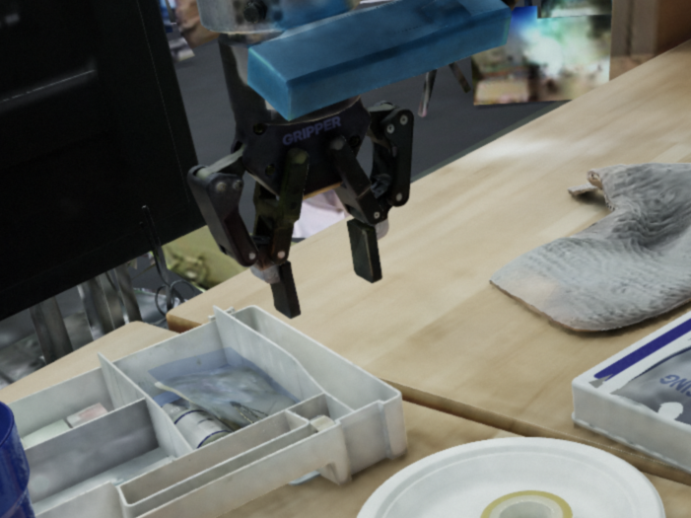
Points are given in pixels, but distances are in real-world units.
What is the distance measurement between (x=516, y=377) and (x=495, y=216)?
30.1cm

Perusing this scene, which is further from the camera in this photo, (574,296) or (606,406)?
(574,296)

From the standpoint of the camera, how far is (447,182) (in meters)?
1.130

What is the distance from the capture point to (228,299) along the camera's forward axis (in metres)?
0.955

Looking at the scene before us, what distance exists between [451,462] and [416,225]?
1.439 ft

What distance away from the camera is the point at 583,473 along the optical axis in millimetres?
595

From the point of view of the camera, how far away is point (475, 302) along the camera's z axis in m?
0.857

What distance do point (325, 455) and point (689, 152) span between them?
0.587m

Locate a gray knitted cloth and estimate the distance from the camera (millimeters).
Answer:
[673, 237], 848 millimeters

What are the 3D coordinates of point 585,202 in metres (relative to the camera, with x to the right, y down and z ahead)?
(0.213, -0.050, 1.006)

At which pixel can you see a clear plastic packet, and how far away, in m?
(231, 376), 0.751 m

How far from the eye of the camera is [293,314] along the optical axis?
66.4cm

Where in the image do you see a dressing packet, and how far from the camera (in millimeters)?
(679, 373), 644 millimeters

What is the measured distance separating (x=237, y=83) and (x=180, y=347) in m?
0.261

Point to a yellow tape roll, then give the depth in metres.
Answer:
[526, 505], 0.570 metres

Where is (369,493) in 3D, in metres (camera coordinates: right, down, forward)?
(0.014, 0.134, 0.647)

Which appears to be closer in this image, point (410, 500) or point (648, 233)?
point (410, 500)

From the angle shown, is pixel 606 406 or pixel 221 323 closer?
pixel 606 406

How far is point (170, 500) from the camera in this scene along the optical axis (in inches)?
24.21

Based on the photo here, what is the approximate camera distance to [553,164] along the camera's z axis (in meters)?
1.119

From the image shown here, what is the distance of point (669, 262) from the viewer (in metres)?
0.823
